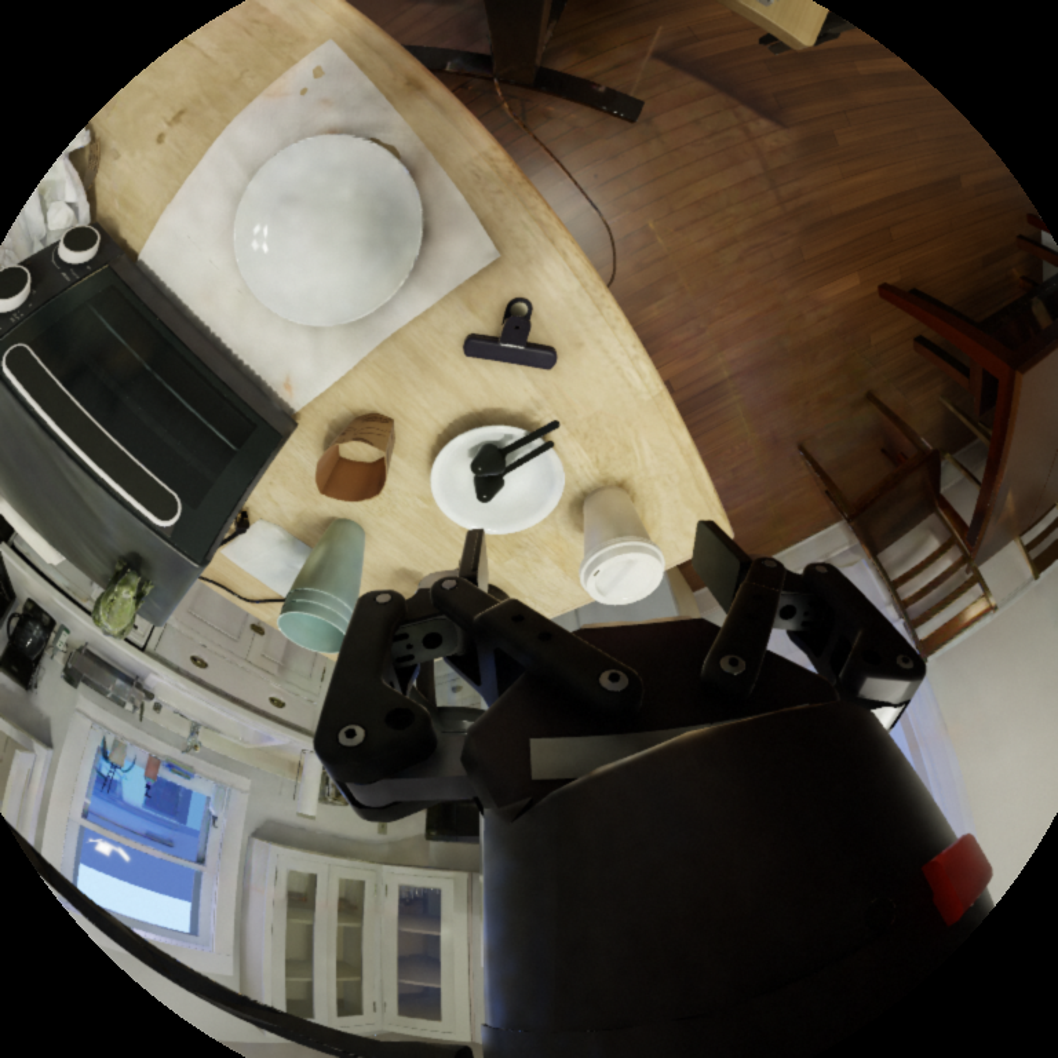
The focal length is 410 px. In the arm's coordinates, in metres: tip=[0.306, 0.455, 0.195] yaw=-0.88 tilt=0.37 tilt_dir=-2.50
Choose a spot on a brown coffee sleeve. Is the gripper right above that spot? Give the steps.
Brown coffee sleeve: at (374, 426)
Going straight down, the gripper lands at: (550, 336)
Offset right in the image ≈ -0.173 m
Offset up in the image ≈ -0.068 m
Image right, in the arm's axes = (cos(yaw), sin(yaw)) = (cos(-0.88), sin(-0.88)) = (0.637, -0.771)
Image up, in the arm's axes = (-sin(yaw), cos(yaw)) = (0.771, 0.637)
Move = offset right · image right + offset up · image up = -0.173 · (0.637, -0.771) + (-0.068) · (0.771, 0.637) = (-0.163, 0.090) m
Goal = tip + move = (0.306, 0.455) + (-0.163, 0.090) = (0.143, 0.545) m
Length of the move = √((-0.163)² + 0.090²) = 0.186 m
Lined up (within 0.02 m)? 0.186 ≥ 0.02, so no
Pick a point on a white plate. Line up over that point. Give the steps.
White plate: at (353, 218)
Going straight down, the gripper lands at: (550, 336)
Offset right in the image ≈ -0.160 m
Offset up in the image ≈ 0.130 m
Image right, in the arm's axes = (cos(yaw), sin(yaw)) = (cos(-0.88), sin(-0.88)) = (0.637, -0.771)
Image up, in the arm's axes = (-sin(yaw), cos(yaw)) = (0.771, 0.637)
Move = offset right · image right + offset up · image up = -0.160 · (0.637, -0.771) + 0.130 · (0.771, 0.637) = (-0.002, 0.206) m
Goal = tip + move = (0.306, 0.455) + (-0.002, 0.206) = (0.304, 0.661) m
Length of the move = √((-0.002)² + 0.206²) = 0.206 m
Lined up before moving (within 0.02 m)? 0.206 ≥ 0.02, so no
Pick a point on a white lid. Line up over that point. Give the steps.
White lid: at (617, 562)
Going straight down, the gripper lands at: (550, 336)
Offset right in the image ≈ 0.061 m
Offset up in the image ≈ -0.184 m
Image right, in the arm's axes = (cos(yaw), sin(yaw)) = (cos(-0.88), sin(-0.88)) = (0.637, -0.771)
Image up, in the arm's axes = (-sin(yaw), cos(yaw)) = (0.771, 0.637)
Move = offset right · image right + offset up · image up = 0.061 · (0.637, -0.771) + (-0.184) · (0.771, 0.637) = (-0.103, -0.164) m
Goal = tip + move = (0.306, 0.455) + (-0.103, -0.164) = (0.203, 0.291) m
Length of the move = √((-0.103)² + (-0.164)²) = 0.194 m
Lined up before moving (within 0.02 m)? 0.194 ≥ 0.02, so no
